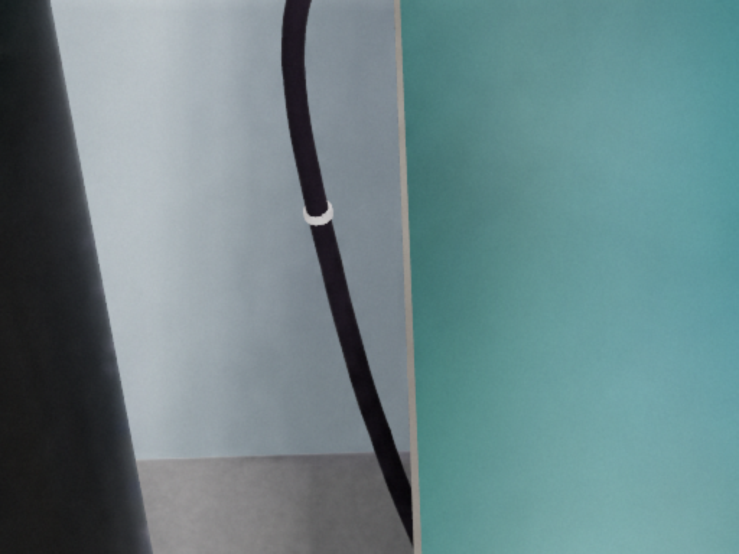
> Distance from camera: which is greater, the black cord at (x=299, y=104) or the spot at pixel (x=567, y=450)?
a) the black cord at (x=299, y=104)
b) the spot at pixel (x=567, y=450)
a
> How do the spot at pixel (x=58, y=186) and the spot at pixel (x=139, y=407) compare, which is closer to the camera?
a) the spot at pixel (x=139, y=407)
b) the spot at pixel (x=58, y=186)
b
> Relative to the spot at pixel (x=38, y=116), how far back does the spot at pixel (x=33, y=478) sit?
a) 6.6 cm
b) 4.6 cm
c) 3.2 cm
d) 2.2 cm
a
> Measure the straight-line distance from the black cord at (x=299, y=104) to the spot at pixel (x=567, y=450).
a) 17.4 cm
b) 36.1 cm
a
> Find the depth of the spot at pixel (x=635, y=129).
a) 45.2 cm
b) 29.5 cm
a
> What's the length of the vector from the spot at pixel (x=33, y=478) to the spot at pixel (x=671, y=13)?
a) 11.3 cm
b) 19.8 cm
b
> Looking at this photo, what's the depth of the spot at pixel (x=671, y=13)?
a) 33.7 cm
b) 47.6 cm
b
